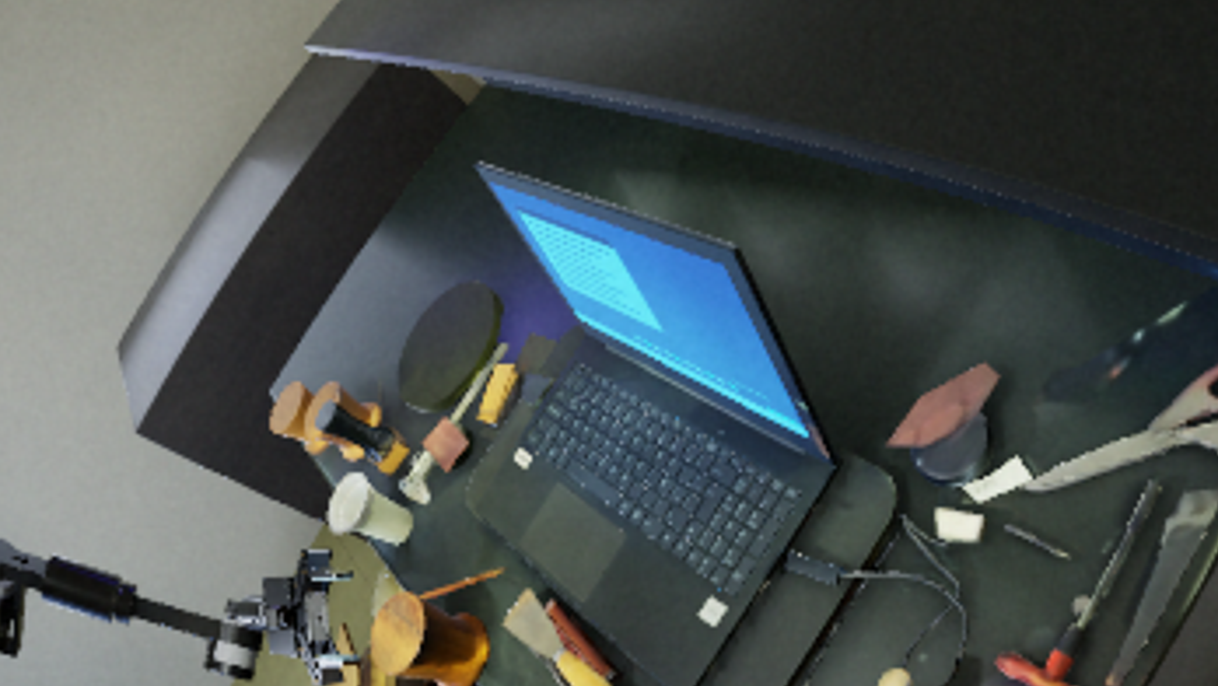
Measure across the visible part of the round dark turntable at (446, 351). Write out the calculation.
Actual size ≈ 19.1 cm
Edges: (413, 406), (486, 285)
Size in pixels = √((486 - 413)² + (406 - 285)²) = 141 px
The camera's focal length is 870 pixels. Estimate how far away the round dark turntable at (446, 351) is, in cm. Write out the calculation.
Depth = focal length × actual size / size in pixels = 870 × 19.1 / 141 = 117.9 cm
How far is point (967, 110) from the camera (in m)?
0.44
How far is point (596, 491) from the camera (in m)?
0.85
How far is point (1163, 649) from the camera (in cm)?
55.3
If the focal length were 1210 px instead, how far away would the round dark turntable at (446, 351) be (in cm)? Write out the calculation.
Depth = focal length × actual size / size in pixels = 1210 × 19.1 / 141 = 163.9 cm
